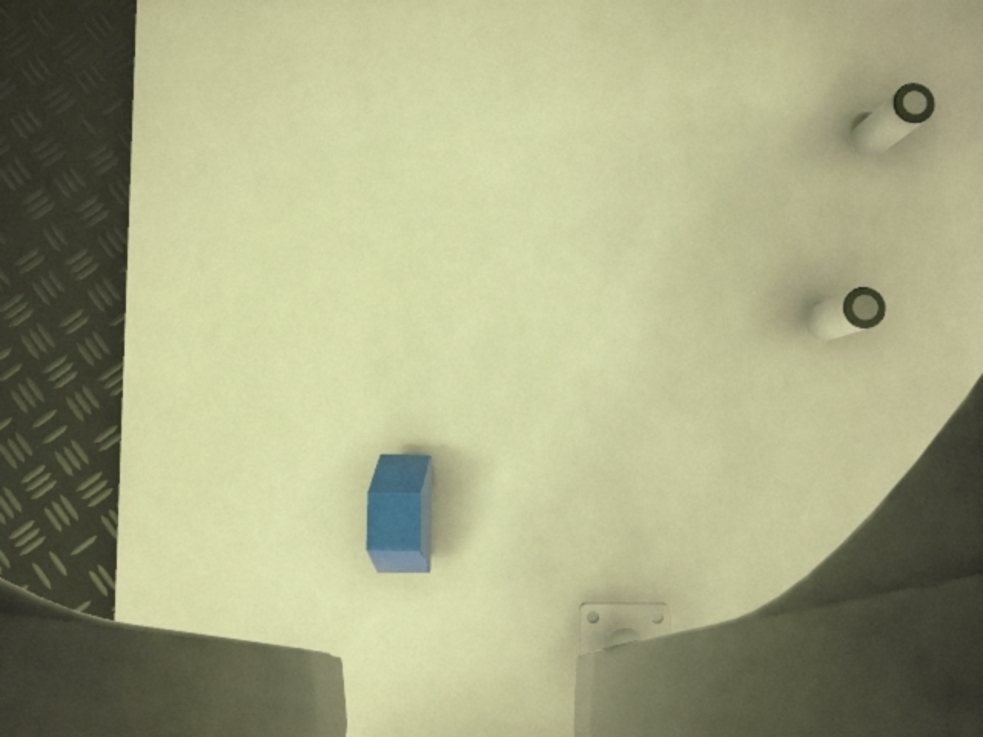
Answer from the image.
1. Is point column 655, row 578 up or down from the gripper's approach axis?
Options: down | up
down
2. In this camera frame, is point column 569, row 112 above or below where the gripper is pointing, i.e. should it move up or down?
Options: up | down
up
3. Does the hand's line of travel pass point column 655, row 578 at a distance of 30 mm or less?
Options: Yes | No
No
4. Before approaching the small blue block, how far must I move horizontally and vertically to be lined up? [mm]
Left: 12 mm, up: 3 mm.
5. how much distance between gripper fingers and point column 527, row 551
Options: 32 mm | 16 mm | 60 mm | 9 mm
60 mm
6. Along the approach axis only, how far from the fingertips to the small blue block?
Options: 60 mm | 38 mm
38 mm
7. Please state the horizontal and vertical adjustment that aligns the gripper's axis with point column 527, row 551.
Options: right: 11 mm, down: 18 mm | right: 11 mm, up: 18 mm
right: 11 mm, down: 18 mm
